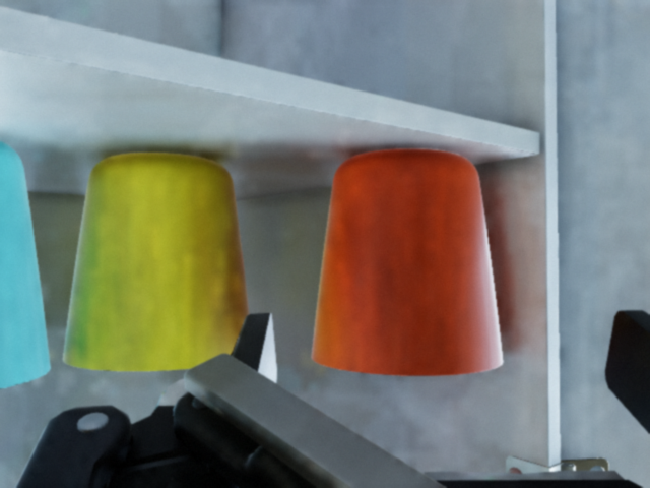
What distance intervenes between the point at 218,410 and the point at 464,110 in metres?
0.215

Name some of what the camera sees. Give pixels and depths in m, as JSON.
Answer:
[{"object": "yellow-green cup", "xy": [174, 239], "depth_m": 0.224}, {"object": "orange cup", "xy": [414, 240], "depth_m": 0.213}]

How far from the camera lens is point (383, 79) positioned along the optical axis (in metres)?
0.314

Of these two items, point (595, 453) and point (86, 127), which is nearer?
point (86, 127)

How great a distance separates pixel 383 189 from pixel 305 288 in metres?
0.158

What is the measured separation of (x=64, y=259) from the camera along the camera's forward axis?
1.257ft

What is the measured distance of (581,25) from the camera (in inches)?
9.91

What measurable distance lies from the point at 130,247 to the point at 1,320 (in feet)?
0.165

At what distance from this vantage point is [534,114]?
0.244m

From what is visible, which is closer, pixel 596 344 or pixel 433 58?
pixel 596 344

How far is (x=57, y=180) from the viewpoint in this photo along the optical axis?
320 mm

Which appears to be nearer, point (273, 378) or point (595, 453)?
point (273, 378)

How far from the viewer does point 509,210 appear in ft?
0.827

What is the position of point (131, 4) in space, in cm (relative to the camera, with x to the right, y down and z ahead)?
(-13.5, -16.7, 41.4)

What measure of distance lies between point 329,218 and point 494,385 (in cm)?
10.3

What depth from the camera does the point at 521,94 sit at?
24.9 centimetres

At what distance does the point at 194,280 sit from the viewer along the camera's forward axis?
22.6 cm

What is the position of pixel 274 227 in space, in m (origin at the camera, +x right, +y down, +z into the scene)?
(-0.033, -0.011, 0.394)
